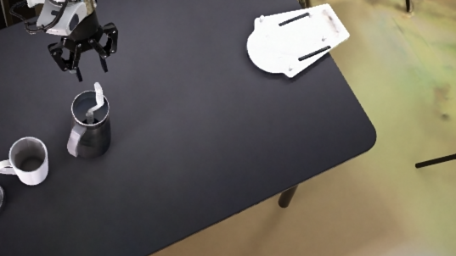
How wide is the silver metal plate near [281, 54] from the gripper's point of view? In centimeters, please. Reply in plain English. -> About 17 centimeters.
